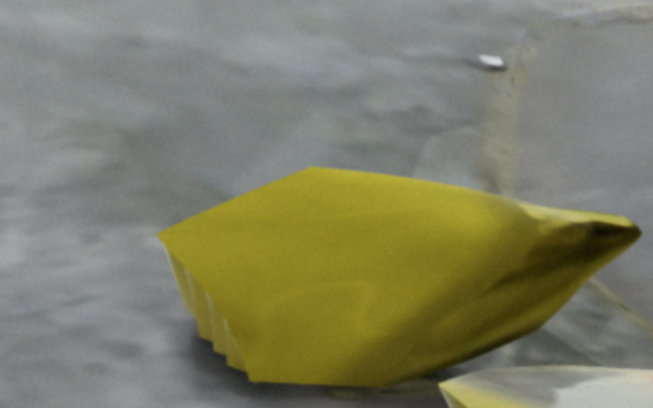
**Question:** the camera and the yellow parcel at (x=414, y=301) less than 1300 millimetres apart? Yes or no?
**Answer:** Yes.

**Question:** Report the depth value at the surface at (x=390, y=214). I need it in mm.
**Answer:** 786

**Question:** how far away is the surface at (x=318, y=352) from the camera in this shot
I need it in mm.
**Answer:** 793

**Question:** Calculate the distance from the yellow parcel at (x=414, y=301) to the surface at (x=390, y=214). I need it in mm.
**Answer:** 60

